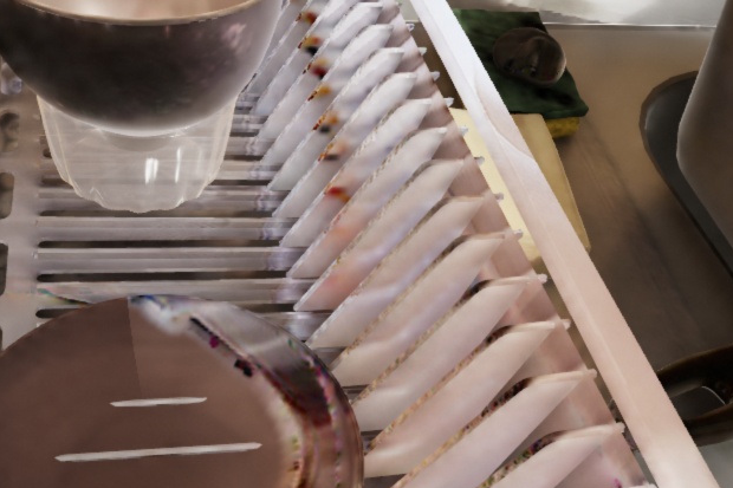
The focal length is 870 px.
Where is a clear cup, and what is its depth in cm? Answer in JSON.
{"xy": [98, 173], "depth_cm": 33.0}
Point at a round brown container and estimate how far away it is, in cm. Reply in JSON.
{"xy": [11, 482], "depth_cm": 26.1}
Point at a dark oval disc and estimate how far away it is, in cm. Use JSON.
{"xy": [525, 59], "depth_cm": 46.4}
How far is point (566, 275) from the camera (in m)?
0.25
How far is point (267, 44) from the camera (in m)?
0.31
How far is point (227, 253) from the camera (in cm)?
34.5
